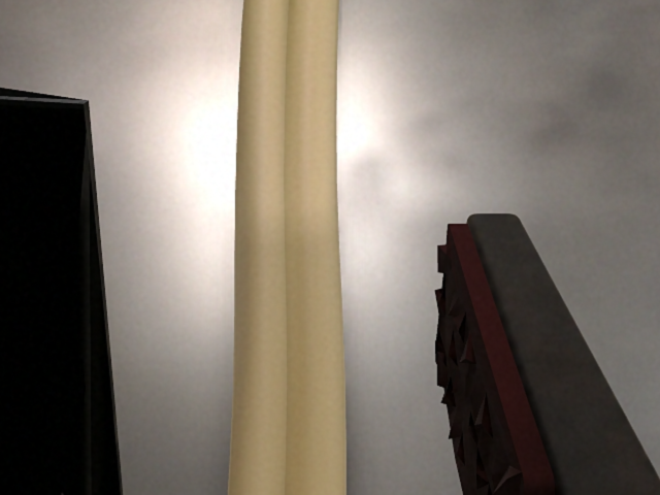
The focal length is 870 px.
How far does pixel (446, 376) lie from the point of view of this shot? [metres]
0.089 metres.
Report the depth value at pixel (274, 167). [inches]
The depth is 6.5 inches.
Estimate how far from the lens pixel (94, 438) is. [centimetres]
Pixel (94, 438) sits about 2.1 centimetres away.
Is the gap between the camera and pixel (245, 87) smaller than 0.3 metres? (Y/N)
Y
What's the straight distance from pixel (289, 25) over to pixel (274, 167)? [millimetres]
About 34 millimetres, straight-line.
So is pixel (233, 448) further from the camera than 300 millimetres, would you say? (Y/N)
N
